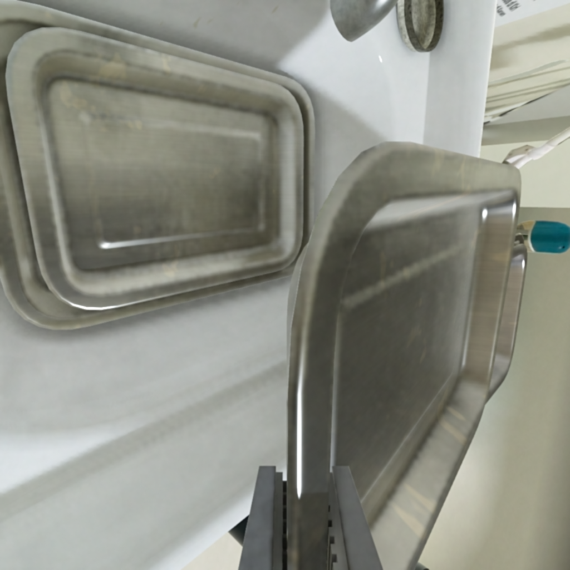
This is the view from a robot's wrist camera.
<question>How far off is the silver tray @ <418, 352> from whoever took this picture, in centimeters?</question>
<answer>18</answer>
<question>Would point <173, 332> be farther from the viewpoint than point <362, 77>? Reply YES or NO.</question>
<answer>NO.</answer>
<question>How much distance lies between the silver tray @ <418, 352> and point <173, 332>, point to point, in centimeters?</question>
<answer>21</answer>
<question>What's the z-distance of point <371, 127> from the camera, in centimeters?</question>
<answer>41</answer>
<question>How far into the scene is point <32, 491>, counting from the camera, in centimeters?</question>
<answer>20</answer>
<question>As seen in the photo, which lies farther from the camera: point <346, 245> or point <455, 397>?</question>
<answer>point <455, 397></answer>
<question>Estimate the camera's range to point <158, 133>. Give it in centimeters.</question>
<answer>30</answer>
